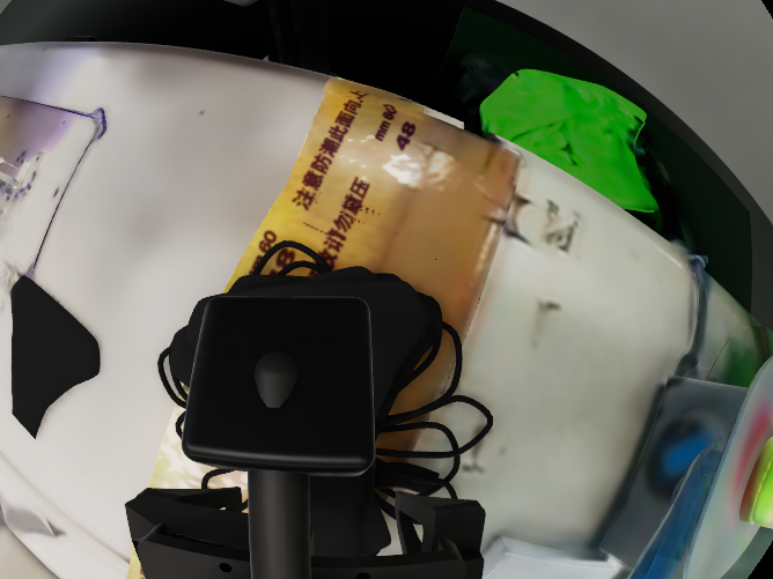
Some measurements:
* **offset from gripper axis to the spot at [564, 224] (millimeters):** right: 222 and up: 192
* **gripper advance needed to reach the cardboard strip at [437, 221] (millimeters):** 70
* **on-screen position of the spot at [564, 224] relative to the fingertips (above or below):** above
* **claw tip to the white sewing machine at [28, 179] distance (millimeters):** 444
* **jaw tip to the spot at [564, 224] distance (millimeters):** 304
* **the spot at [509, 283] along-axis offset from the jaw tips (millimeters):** 81
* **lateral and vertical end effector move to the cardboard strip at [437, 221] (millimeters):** right: 90 and up: 185
